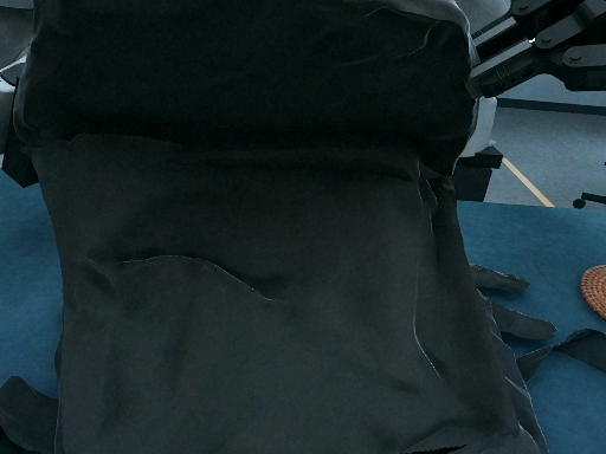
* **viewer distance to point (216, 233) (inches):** 12.9
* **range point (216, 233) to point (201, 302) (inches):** 2.1
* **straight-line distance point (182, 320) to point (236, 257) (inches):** 2.3
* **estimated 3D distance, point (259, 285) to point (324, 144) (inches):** 4.1
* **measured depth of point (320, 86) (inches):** 12.0
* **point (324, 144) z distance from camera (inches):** 13.3
